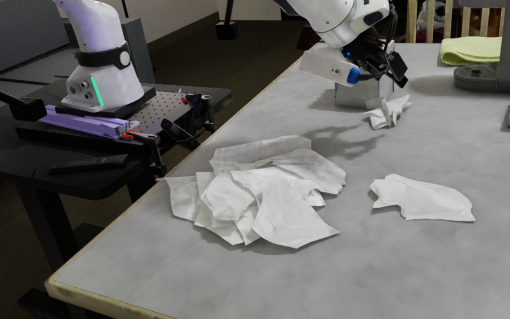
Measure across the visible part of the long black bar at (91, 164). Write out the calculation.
Physical span ≈ 18.6 cm
Opposite edges: (48, 170), (130, 160)
Apparent span = √((130 − 48)² + (170 − 160)²) = 83 px
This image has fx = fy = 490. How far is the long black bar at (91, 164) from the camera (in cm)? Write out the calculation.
Distance from the camera = focal length × physical span ÷ apparent span = 490 × 18.6 ÷ 83 = 109.8 cm
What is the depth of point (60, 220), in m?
1.37
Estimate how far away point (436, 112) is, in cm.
107.8
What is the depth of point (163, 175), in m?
1.17
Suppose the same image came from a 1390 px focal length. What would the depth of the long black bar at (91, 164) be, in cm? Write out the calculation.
Distance from the camera = focal length × physical span ÷ apparent span = 1390 × 18.6 ÷ 83 = 311.5 cm
